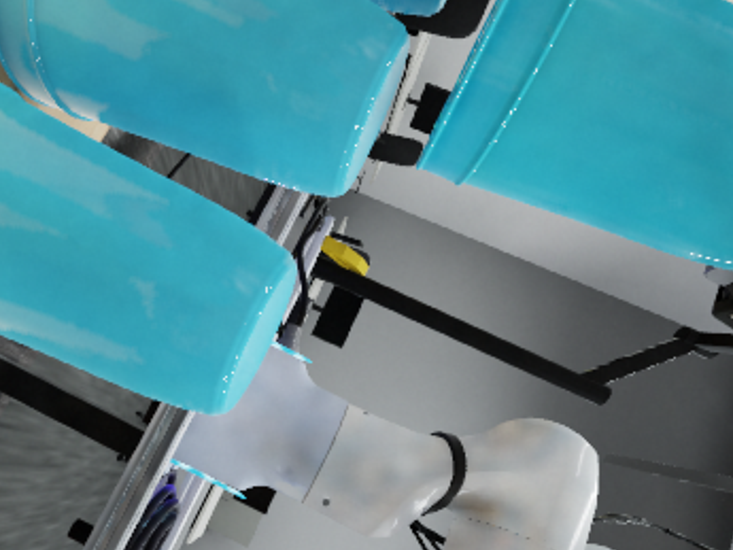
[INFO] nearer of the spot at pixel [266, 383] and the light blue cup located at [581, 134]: the light blue cup located at [581, 134]
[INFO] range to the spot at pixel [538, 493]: 435 mm
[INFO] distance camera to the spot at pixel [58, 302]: 107 mm
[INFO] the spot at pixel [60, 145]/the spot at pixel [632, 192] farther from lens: the spot at pixel [632, 192]
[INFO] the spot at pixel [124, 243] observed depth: 110 mm
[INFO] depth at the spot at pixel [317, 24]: 147 mm
